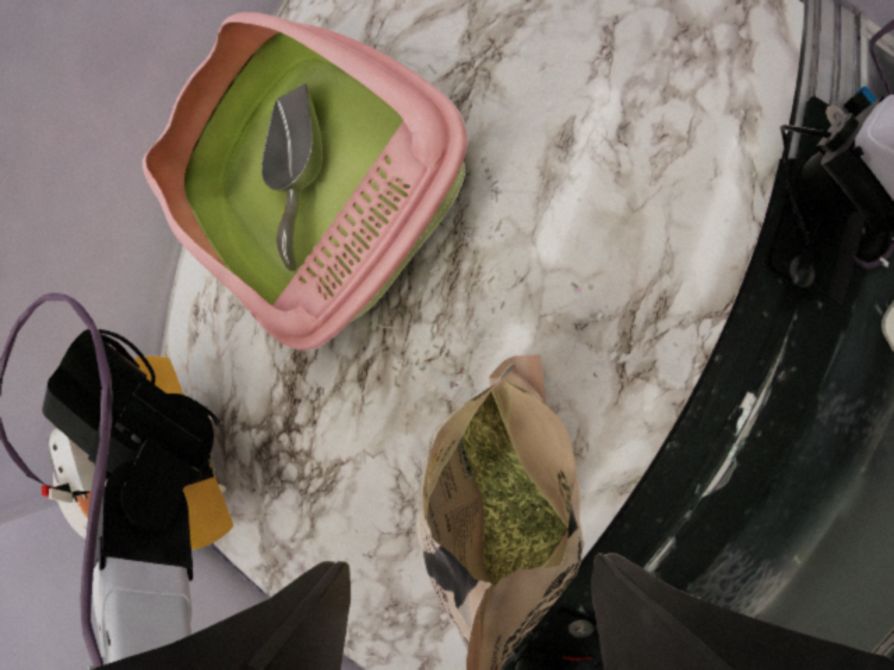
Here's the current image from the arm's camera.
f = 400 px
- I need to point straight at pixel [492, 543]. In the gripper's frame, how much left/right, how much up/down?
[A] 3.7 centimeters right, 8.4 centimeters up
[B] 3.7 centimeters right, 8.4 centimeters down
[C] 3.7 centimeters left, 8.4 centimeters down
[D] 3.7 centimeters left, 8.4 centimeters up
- B
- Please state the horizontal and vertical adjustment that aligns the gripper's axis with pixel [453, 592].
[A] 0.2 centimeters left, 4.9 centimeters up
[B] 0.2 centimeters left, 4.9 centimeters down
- B
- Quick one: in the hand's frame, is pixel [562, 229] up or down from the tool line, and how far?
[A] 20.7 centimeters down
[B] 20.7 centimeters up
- B
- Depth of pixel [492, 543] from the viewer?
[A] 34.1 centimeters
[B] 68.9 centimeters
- A
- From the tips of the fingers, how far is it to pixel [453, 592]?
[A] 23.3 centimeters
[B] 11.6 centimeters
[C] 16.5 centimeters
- B
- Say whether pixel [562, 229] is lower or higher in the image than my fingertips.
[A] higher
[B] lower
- A
